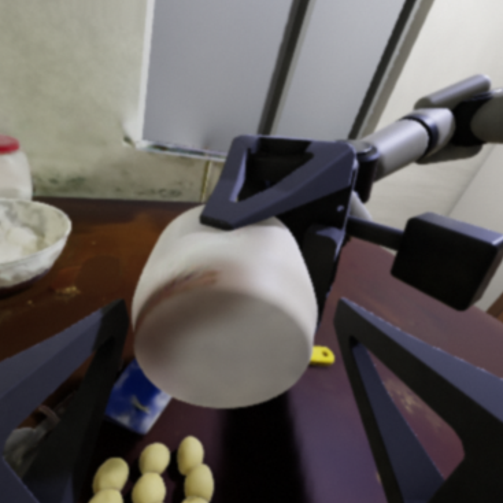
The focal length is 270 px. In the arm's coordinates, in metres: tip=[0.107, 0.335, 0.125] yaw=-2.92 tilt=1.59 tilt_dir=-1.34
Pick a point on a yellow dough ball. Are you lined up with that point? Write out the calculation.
Yellow dough ball: pixel (118, 466)
Where the gripper would land if lowered straight down: (213, 365)
Gap right in the image ≈ -0.050 m
Gap up in the image ≈ 0.045 m (measured parallel to the ground, though from here the point appears below the landing spot)
Image right, in the arm's axes = (cos(yaw), sin(yaw)) = (cos(-2.92), sin(-2.92)) = (-0.976, -0.220)
Image up, in the arm's axes = (-sin(yaw), cos(yaw)) = (0.220, -0.976)
Move = gap right * image right + gap up * image up = -0.050 * (-0.976, -0.220) + 0.045 * (0.220, -0.976) = (0.059, -0.033) m
Goal = tip + move = (0.107, 0.335) + (0.059, -0.033) = (0.166, 0.302) m
Distance to move = sqrt(0.059^2 + (-0.033)^2) = 0.068 m
Lined up (within 0.02 m)? 0.068 >= 0.02, so no
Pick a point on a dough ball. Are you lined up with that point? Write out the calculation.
Dough ball: pixel (158, 452)
Where the gripper would land if lowered straight down: (213, 365)
Gap right in the image ≈ -0.014 m
Gap up in the image ≈ 0.061 m (measured parallel to the ground, though from here the point appears below the landing spot)
Image right, in the arm's axes = (cos(yaw), sin(yaw)) = (cos(-2.92), sin(-2.92)) = (-0.976, -0.220)
Image up, in the arm's axes = (-sin(yaw), cos(yaw)) = (0.220, -0.976)
Move = gap right * image right + gap up * image up = -0.014 * (-0.976, -0.220) + 0.061 * (0.220, -0.976) = (0.027, -0.056) m
Goal = tip + move = (0.107, 0.335) + (0.027, -0.056) = (0.134, 0.279) m
Distance to move = sqrt(0.027^2 + (-0.056)^2) = 0.062 m
Lined up (within 0.02 m)? 0.062 >= 0.02, so no
